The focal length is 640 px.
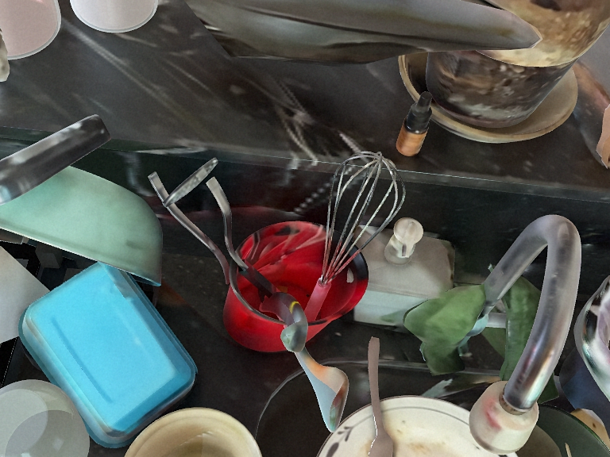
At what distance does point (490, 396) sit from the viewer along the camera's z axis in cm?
53.5

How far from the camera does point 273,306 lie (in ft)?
2.325

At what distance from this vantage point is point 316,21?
24.68 inches

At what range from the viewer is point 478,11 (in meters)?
0.551

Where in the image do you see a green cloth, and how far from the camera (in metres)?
(440, 332), 0.751 metres

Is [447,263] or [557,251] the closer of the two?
[557,251]

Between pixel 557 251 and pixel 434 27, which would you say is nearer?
pixel 557 251

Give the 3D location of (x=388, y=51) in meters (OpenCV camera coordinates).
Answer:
(0.082, -0.175, 0.640)

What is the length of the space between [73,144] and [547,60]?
45.0cm

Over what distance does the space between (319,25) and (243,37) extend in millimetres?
96

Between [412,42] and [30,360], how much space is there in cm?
54.1

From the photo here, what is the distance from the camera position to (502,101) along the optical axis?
672mm

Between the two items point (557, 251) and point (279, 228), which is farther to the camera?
point (279, 228)

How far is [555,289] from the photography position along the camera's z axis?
1.624 feet

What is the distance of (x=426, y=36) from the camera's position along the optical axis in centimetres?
58.7

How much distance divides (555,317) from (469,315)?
0.786ft

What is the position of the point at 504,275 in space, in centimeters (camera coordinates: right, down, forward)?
(20.9, 4.9, 67.4)

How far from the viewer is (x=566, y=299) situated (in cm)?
49.1
